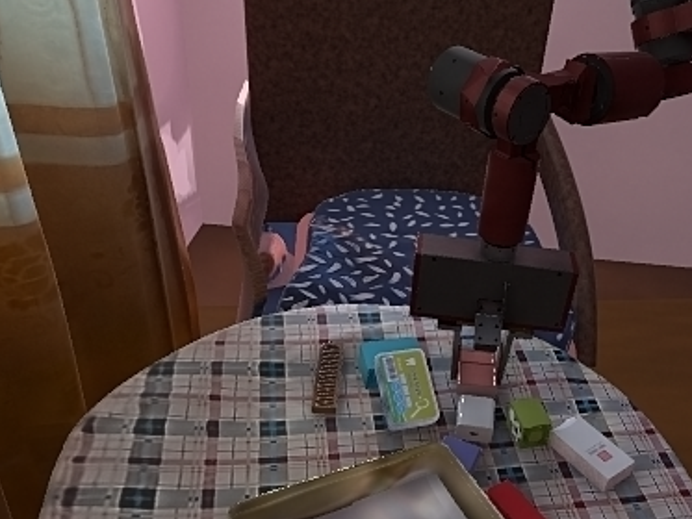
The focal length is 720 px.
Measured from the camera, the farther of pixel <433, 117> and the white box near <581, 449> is pixel <433, 117>.
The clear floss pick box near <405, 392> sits 0.725 metres from the camera.
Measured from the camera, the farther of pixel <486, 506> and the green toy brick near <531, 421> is the green toy brick near <531, 421>.
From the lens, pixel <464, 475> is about 0.604 metres away.
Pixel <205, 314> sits 1.831 metres from the camera.
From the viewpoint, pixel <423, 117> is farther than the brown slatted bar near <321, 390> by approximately 0.563 metres.
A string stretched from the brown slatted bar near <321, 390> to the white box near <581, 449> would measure 0.275 metres.
